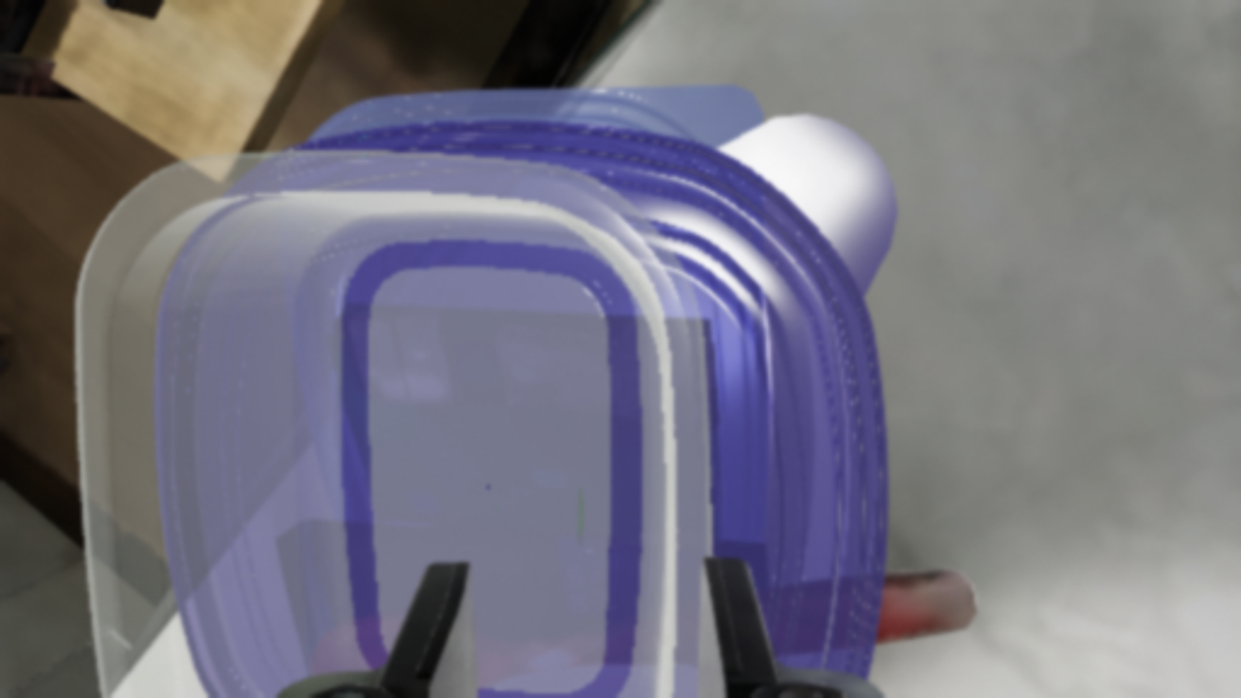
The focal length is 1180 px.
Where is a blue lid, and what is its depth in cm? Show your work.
Pixel: (667, 117)
Endpoints: (329, 117), (763, 117)
Size in the image = 763 − 329 = 434 px
Physical size ≈ 9.9 cm
Depth = focal length × physical size / size in the image = 1180 × 9.9 / 434 = 26.9 cm
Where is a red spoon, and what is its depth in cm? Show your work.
Pixel: (927, 609)
Endpoints: (882, 607), (976, 607)
Size in the image = 976 − 882 = 94 px
Physical size ≈ 2.0 cm
Depth = focal length × physical size / size in the image = 1180 × 2.0 / 94 = 25.1 cm
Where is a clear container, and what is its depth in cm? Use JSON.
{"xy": [168, 359], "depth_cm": 22.6}
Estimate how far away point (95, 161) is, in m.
1.323
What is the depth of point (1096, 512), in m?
0.312
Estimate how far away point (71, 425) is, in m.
1.367
